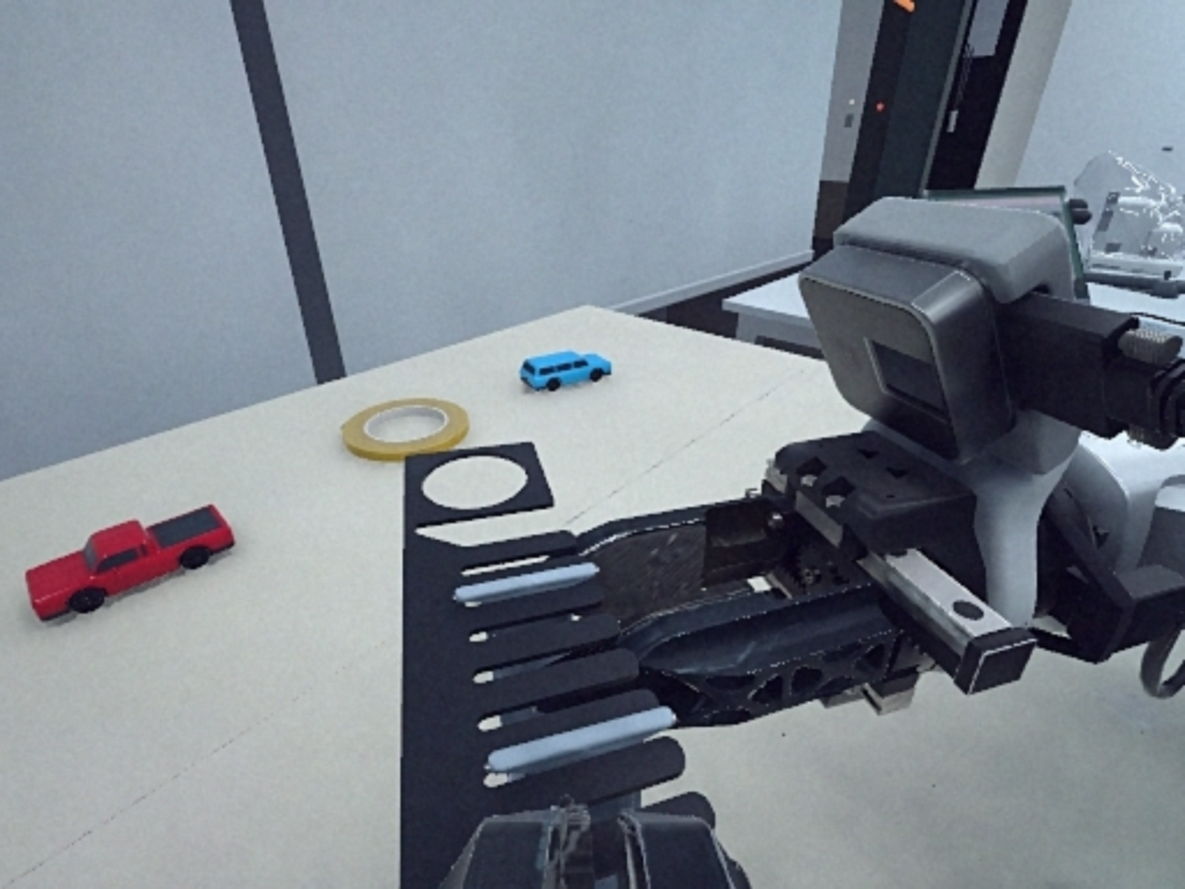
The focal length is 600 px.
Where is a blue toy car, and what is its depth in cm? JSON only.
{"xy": [547, 373], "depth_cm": 65.8}
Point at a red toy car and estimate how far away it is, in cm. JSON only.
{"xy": [86, 577], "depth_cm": 36.1}
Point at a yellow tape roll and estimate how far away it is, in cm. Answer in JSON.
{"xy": [355, 427], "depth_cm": 56.6}
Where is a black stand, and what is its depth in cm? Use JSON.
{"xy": [440, 804], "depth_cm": 9.1}
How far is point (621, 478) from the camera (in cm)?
50.9
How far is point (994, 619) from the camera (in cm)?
11.3
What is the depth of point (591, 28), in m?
0.993
